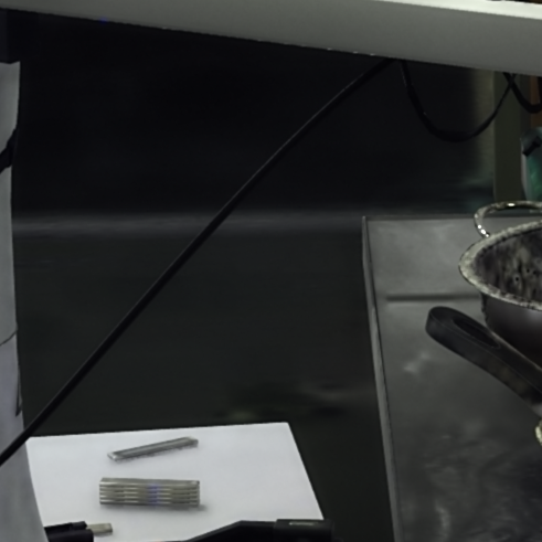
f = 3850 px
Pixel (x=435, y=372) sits 2.63 m from the camera.
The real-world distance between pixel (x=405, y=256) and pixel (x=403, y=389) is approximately 0.32 m.
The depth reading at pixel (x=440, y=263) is 2.89 m.
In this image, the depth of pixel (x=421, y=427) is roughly 2.52 m.
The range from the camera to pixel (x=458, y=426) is 2.52 m.
